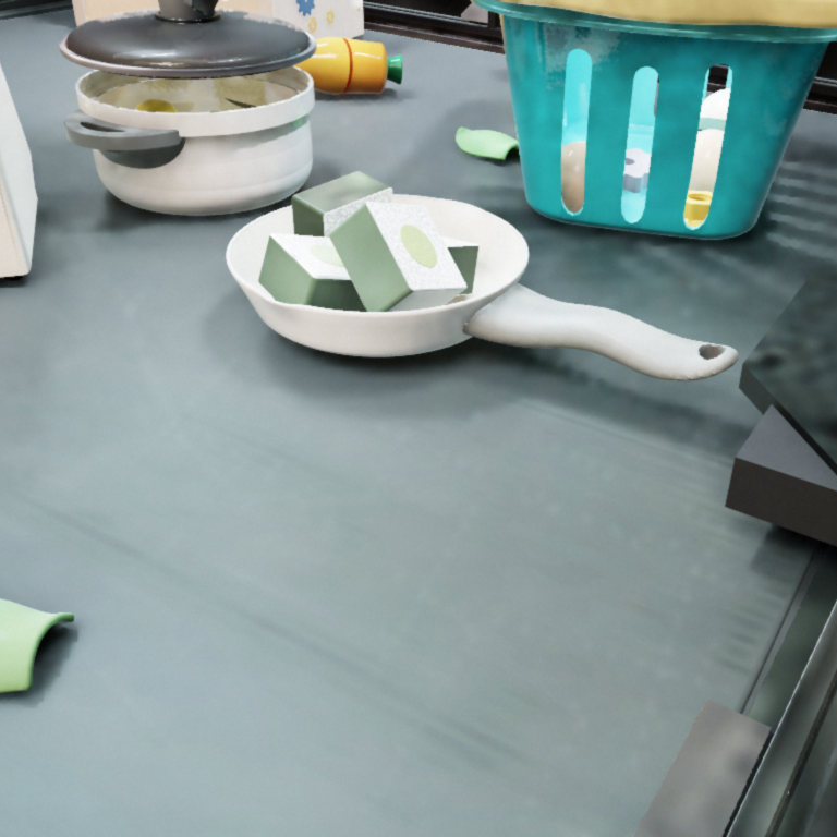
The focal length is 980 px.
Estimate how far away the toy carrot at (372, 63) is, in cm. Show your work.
True size ≈ 3.4 cm
Edges: (372, 41), (372, 93)
Size in the image = 93 - 41 = 52 px
Depth = focal length × true size / size in the image = 980 × 3.4 / 52 = 64.1 cm
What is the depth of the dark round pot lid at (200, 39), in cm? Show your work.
True size ≈ 12.1 cm
Edges: (59, 39), (316, 39)
Size in the image = 316 - 59 = 257 px
Depth = focal length × true size / size in the image = 980 × 12.1 / 257 = 46.1 cm
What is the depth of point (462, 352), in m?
0.389
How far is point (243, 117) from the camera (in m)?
0.465
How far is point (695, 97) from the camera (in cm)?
44.1
